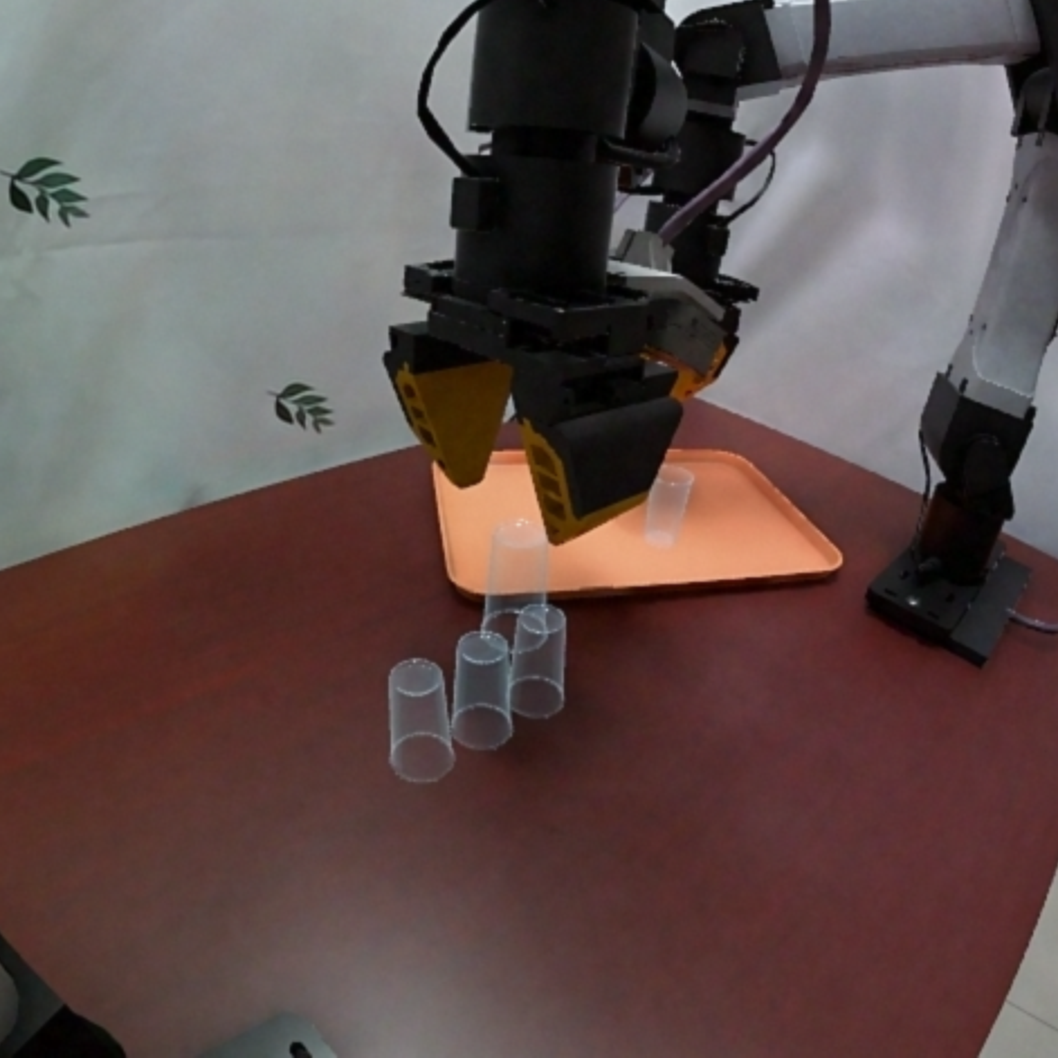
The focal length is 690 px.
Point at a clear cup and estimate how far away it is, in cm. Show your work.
Pixel: (526, 607)
Opposite edges: (514, 518), (514, 653)
Size in pixels = 653 - 518 = 135 px
Real size ≈ 6.1 cm
Depth = focal length * real size / size in pixels = 690 * 6.1 / 135 = 31.2 cm
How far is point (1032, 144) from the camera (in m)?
0.350
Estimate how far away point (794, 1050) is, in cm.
19.8
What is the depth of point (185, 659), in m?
0.338
